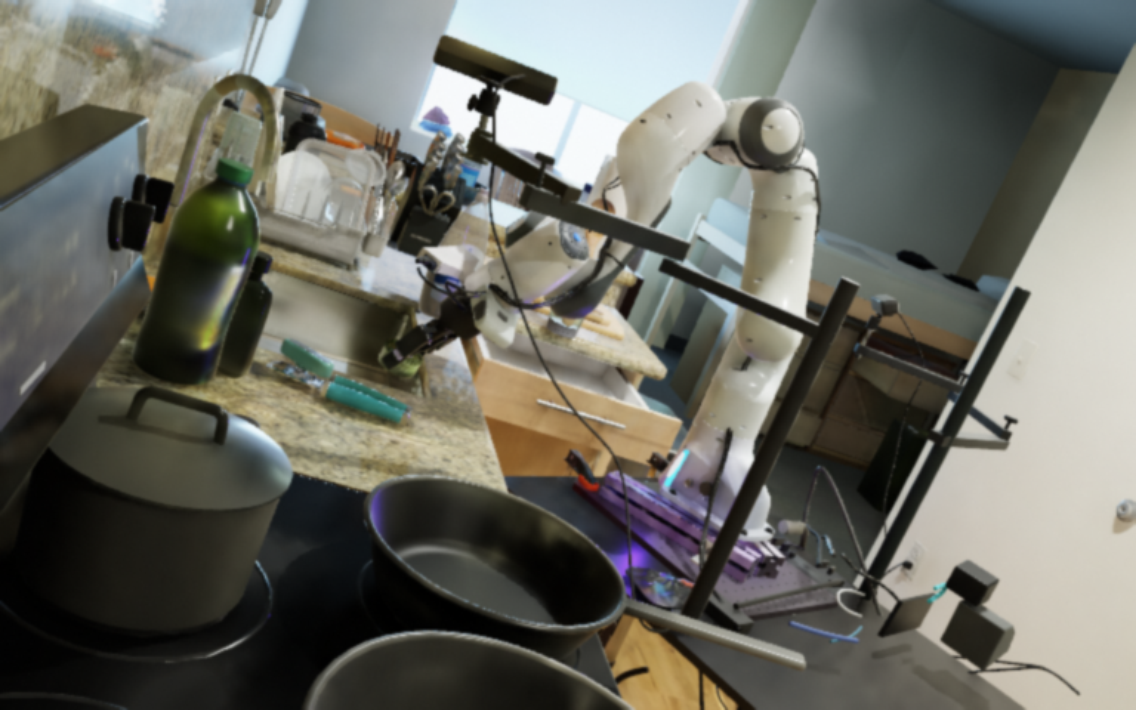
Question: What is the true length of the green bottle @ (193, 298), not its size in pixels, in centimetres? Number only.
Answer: 26.4

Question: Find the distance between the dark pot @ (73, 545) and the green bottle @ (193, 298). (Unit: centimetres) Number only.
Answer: 54.3

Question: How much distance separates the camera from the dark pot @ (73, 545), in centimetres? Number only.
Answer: 75.7

